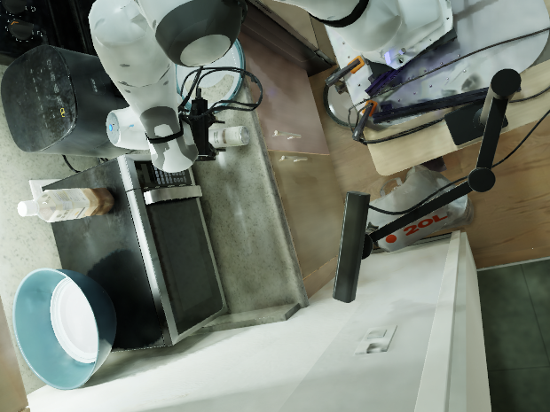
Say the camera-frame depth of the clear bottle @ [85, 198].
about 945 millimeters

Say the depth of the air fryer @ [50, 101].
about 1069 millimeters

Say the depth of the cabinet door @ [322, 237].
about 1490 millimeters

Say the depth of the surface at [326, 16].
about 662 millimeters

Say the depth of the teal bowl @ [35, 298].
about 1061 millimeters

